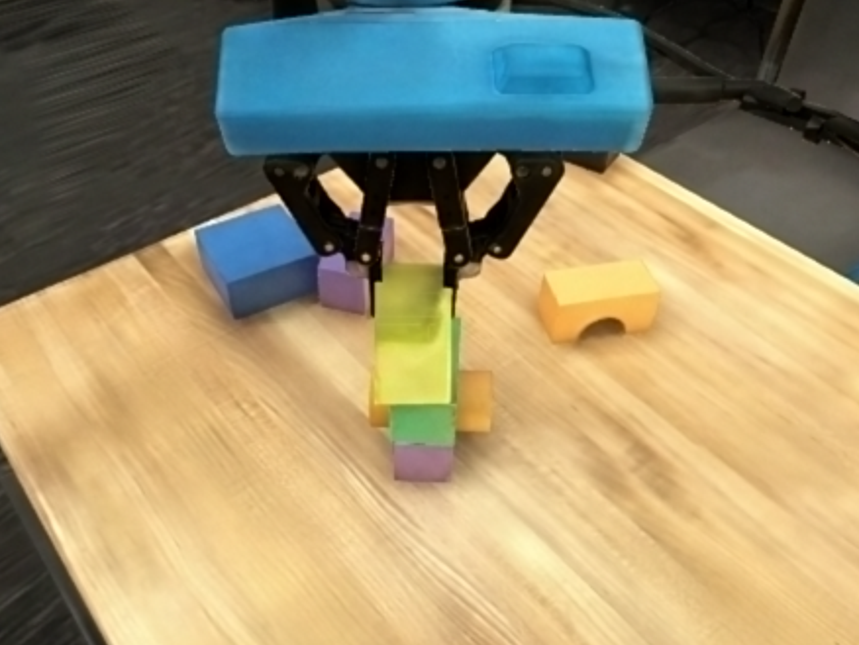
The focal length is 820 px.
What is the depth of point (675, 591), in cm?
46.6
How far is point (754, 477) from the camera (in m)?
0.519
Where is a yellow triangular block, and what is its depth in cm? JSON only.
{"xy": [424, 357], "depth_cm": 42.0}
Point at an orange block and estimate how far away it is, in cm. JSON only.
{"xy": [587, 297], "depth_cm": 58.1}
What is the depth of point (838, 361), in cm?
58.7
